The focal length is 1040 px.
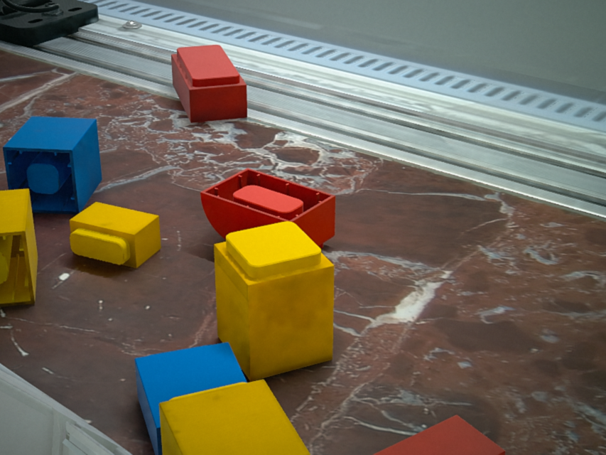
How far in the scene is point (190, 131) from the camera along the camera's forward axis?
56.4 cm

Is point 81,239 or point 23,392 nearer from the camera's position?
point 23,392

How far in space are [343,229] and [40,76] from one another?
10.69 inches

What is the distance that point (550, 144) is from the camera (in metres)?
0.539

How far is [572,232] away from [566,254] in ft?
0.070

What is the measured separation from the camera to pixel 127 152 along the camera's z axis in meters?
0.538

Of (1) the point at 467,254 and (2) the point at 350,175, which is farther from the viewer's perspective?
(2) the point at 350,175

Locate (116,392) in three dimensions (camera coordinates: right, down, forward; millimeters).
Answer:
(-63, 56, 355)

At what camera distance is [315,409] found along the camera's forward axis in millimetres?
346

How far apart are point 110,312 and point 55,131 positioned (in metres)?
0.117

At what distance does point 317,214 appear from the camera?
16.92 inches

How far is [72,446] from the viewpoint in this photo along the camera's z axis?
25.8 cm

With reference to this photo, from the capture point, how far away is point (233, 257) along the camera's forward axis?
1.177 ft

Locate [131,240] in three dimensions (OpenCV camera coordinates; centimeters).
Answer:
(-7.0, 0.5, 42.4)

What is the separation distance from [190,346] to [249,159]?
17.0 centimetres

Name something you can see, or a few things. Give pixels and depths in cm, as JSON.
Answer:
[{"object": "red toy brick", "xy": [192, 67], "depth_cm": 58.1}, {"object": "blue toy brick", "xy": [58, 182], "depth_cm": 47.0}, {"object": "small yellow toy brick", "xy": [103, 242], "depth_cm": 42.5}]

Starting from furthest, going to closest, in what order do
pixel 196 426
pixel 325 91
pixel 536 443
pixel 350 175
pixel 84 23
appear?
pixel 84 23
pixel 325 91
pixel 350 175
pixel 536 443
pixel 196 426

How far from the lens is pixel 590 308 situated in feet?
1.323
